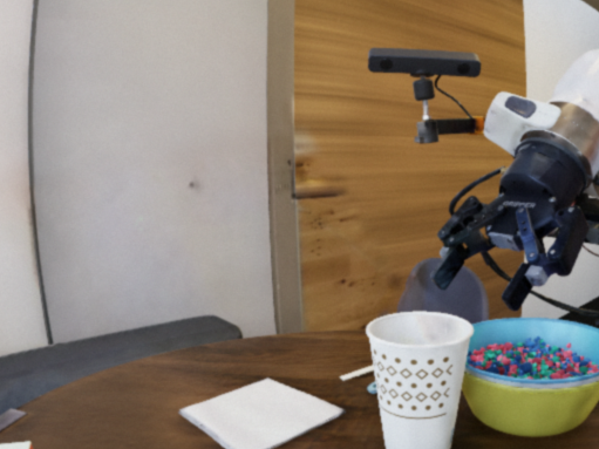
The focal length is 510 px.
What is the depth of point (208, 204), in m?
1.855
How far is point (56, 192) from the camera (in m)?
1.453
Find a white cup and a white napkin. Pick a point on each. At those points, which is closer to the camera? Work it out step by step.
White cup: at (424, 381), depth: about 37.8 cm
White napkin: at (254, 417), depth: about 47.3 cm
Comparison: 37.8 < 47.3
Answer: white cup
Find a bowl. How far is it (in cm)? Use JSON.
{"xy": [564, 334], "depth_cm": 52.8}
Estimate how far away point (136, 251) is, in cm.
167.7
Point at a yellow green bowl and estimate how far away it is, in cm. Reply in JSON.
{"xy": [516, 414], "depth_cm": 41.1}
